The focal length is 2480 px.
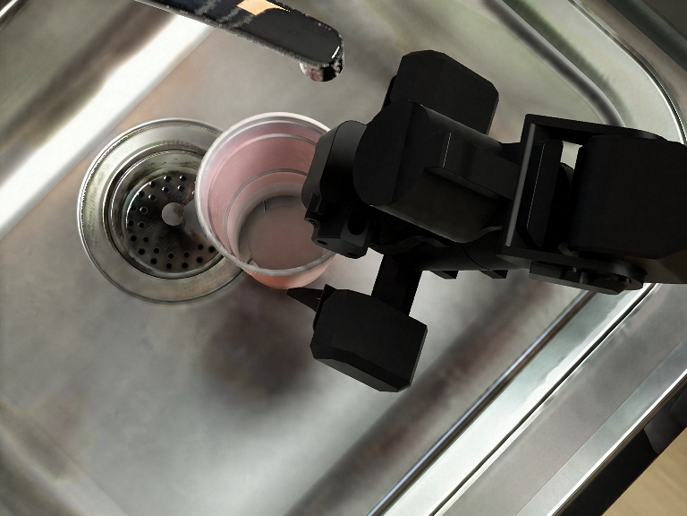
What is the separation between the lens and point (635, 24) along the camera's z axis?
140.3 centimetres

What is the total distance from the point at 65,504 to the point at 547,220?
394mm

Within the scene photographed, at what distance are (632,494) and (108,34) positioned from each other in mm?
449

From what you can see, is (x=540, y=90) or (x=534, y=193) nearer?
(x=534, y=193)

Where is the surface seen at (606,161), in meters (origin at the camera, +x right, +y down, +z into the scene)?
(0.132, -0.048, 1.241)

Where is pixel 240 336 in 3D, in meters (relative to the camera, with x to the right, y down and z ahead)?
(-0.063, 0.048, 1.519)

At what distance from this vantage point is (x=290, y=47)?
1264 mm

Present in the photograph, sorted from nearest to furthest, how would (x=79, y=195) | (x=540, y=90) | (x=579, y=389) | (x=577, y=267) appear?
(x=577, y=267), (x=579, y=389), (x=540, y=90), (x=79, y=195)

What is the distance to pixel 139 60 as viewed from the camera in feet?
5.102

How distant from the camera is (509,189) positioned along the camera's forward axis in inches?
49.37

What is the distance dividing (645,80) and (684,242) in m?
0.199

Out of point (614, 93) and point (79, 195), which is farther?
point (79, 195)

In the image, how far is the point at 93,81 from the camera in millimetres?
1546

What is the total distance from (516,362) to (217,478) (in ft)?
0.766

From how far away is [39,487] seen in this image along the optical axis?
1493 mm

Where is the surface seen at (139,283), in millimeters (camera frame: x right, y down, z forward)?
(-125, 16, 1527)

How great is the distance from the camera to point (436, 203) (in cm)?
124.7

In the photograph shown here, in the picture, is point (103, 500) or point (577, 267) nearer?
point (577, 267)

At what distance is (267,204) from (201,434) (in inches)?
5.86

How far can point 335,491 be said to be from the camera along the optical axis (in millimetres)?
1496

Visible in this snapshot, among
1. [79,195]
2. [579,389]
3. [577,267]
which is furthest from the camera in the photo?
[79,195]

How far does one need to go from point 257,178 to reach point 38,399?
0.190 meters

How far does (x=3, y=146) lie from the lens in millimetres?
1527
